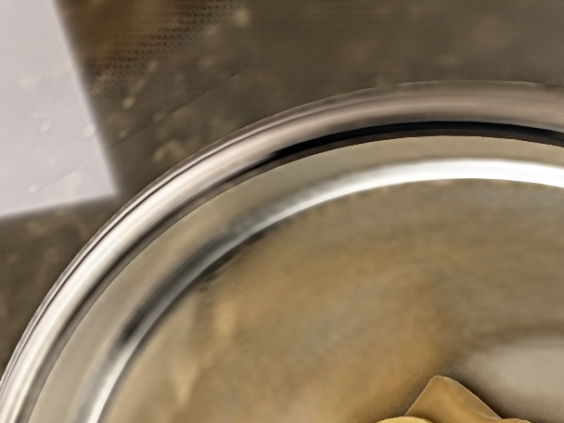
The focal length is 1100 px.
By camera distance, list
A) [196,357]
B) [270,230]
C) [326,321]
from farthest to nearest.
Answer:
[326,321] → [196,357] → [270,230]

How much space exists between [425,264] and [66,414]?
4.42 inches

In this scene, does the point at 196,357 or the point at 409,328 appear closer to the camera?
the point at 196,357

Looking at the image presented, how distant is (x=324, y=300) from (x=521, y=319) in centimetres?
6.1

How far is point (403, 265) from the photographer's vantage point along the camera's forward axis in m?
0.33

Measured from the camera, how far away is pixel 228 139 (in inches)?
9.89

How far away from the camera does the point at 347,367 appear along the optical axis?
1.158ft

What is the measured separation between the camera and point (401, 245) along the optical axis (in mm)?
315

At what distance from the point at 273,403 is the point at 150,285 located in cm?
8.6

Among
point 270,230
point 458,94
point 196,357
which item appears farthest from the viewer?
point 196,357

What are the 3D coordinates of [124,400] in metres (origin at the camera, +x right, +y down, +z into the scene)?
(-0.043, 0.051, 0.298)

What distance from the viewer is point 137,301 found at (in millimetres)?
283

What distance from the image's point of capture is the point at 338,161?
25.1 cm

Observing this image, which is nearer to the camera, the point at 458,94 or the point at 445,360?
the point at 458,94

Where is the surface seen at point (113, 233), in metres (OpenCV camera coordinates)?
(-0.041, 0.005, 0.265)

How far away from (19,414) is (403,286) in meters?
0.12

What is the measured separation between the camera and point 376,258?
320 mm

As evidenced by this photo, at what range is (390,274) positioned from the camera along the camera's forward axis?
328 millimetres

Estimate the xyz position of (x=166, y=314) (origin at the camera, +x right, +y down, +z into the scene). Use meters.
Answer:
(-0.030, 0.027, 0.287)

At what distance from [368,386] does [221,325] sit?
0.227ft

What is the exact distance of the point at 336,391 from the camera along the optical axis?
0.36 meters

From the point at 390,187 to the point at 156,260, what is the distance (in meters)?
0.06

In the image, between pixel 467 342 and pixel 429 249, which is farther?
pixel 467 342
